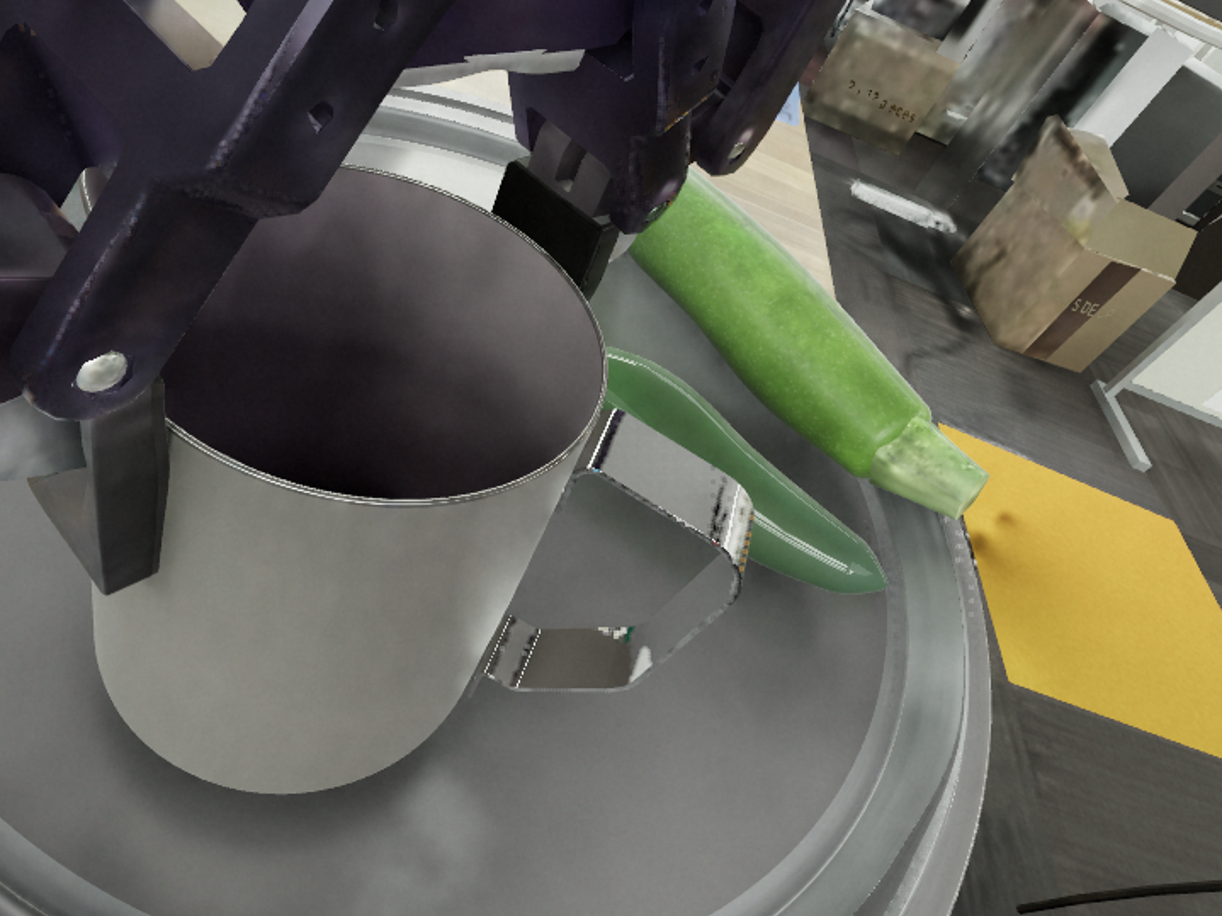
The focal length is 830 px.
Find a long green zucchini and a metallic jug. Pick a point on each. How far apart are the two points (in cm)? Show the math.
Long green zucchini: at (804, 367), depth ≈ 26.5 cm
Metallic jug: at (435, 417), depth ≈ 17.2 cm
Offset across the image ≈ 10.5 cm
Depth offset = 26.5 − 17.2 = 9.3 cm
Distance = √(offset across the image² + depth offset²) = √(10.5² + 9.3²) = 14.0 cm
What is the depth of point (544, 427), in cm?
14.4
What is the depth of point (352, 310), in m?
0.156
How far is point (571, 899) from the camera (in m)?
0.161
